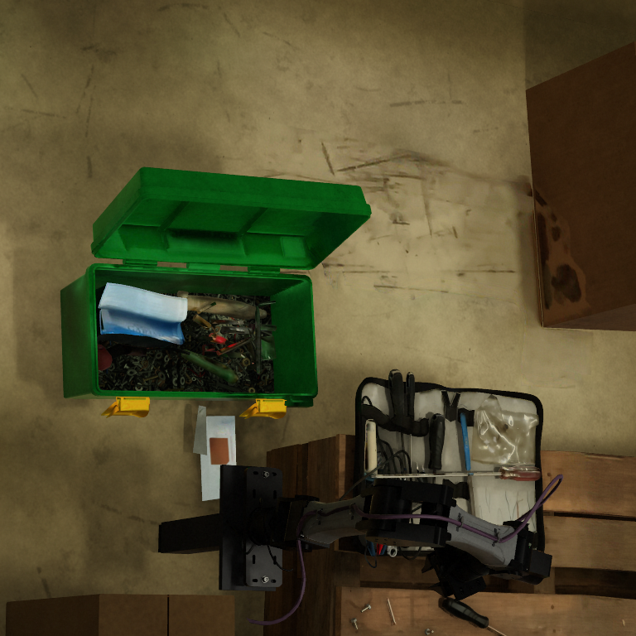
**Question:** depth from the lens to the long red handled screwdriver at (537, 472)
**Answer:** 3.34 meters

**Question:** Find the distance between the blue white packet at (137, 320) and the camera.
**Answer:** 3.21 meters

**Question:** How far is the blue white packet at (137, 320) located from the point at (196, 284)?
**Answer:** 0.15 meters

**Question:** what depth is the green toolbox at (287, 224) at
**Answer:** 3.27 meters

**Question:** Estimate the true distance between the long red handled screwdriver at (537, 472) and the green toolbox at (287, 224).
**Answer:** 0.66 meters

